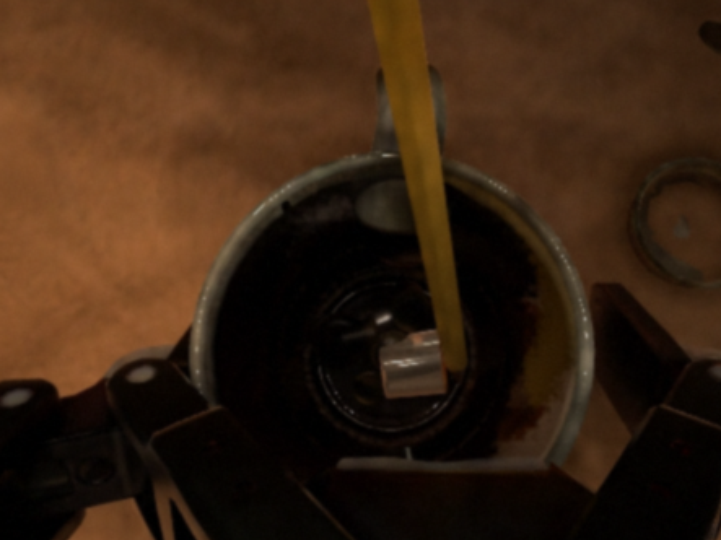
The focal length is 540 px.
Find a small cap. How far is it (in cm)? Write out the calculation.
Pixel: (410, 365)
Opposite edges: (408, 335), (417, 395)
Apparent size = √((417 − 408)² + (395 − 335)²) = 61 px
Real size ≈ 1.8 cm
Depth = focal length × real size ÷ apparent size = 540 × 1.8 ÷ 61 = 15.9 cm
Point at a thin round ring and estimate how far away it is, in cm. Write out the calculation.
Pixel: (642, 244)
Opposite edges: (698, 157), (698, 287)
Apparent size = 287 − 157 = 130 px
Real size ≈ 4.6 cm
Depth = focal length × real size ÷ apparent size = 540 × 4.6 ÷ 130 = 19.1 cm
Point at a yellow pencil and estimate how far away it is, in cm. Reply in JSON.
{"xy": [410, 117], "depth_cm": 8.7}
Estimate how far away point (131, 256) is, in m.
0.192
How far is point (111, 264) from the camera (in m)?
0.192
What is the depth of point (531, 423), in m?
0.113
